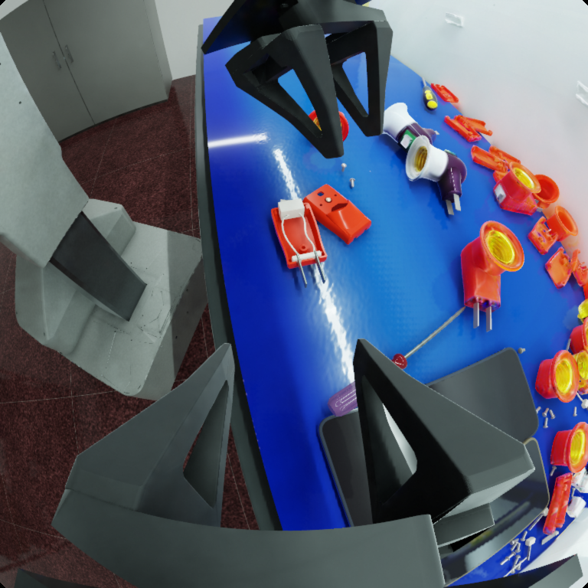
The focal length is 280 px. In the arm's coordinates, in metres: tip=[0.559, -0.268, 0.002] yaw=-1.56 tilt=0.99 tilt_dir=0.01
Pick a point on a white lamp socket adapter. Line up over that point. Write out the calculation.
White lamp socket adapter: at (439, 164)
Where the gripper would land: (291, 375)
Gap right in the image ≈ 0.135 m
Gap up in the image ≈ 0.173 m
Image right, in the arm's axes = (cos(yaw), sin(yaw)) = (cos(-1.56), sin(-1.56)) = (0.011, -1.000)
Image up, in the arm's axes = (-sin(yaw), cos(yaw)) = (1.000, 0.011)
Move = gap right × image right + gap up × image up = 0.135 × (0.011, -1.000) + 0.173 × (1.000, 0.011) = (0.174, -0.133) m
New position = tip + move = (0.559, -0.268) + (0.174, -0.133) = (0.733, -0.401) m
Distance to move = √(0.174² + (-0.133)²) = 0.219 m
Lined up already (within 0.02 m)? 0.219 ≥ 0.02, so no
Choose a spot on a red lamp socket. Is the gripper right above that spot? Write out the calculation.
Red lamp socket: at (485, 259)
Where the gripper would land: (291, 375)
Gap right in the image ≈ 0.141 m
Gap up in the image ≈ 0.068 m
Image right, in the arm's axes = (cos(yaw), sin(yaw)) = (cos(-1.56), sin(-1.56)) = (0.011, -1.000)
Image up, in the arm's axes = (-sin(yaw), cos(yaw)) = (1.000, 0.011)
Move = gap right × image right + gap up × image up = 0.141 × (0.011, -1.000) + 0.068 × (1.000, 0.011) = (0.070, -0.140) m
New position = tip + move = (0.559, -0.268) + (0.070, -0.140) = (0.629, -0.408) m
Distance to move = √(0.070² + (-0.140)²) = 0.157 m
Lined up (within 0.02 m)? 0.157 ≥ 0.02, so no
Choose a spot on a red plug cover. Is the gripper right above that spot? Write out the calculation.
Red plug cover: at (348, 223)
Where the gripper would land: (291, 375)
Gap right in the image ≈ 0.043 m
Gap up in the image ≈ 0.110 m
Image right, in the arm's axes = (cos(yaw), sin(yaw)) = (cos(-1.56), sin(-1.56)) = (0.011, -1.000)
Image up, in the arm's axes = (-sin(yaw), cos(yaw)) = (1.000, 0.011)
Move = gap right × image right + gap up × image up = 0.043 × (0.011, -1.000) + 0.110 × (1.000, 0.011) = (0.110, -0.042) m
New position = tip + move = (0.559, -0.268) + (0.110, -0.042) = (0.669, -0.310) m
Distance to move = √(0.110² + (-0.042)²) = 0.118 m
Lined up (within 0.02 m)? 0.118 ≥ 0.02, so no
